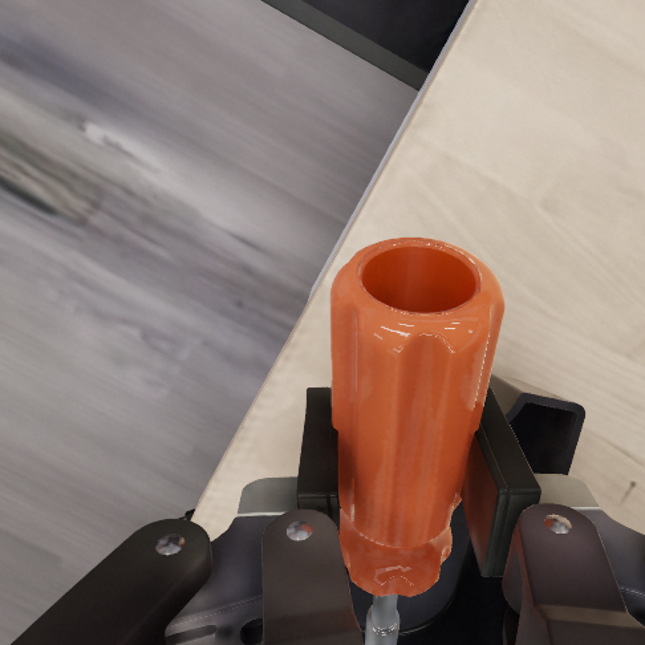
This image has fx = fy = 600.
Input: Tell me if the orange screwdriver at pixel (392,482) is beyond 4.6 cm from the camera.
Output: Yep
Input: Tell me if the point at (617,289) is beyond 70 cm from the camera.
Output: Nope
Input: Tell me if the point at (365,611) is beyond 70 cm from the camera.
Output: Nope
Input: Tell me if the point at (467,567) is beyond 20 cm from the camera.
Output: Yep
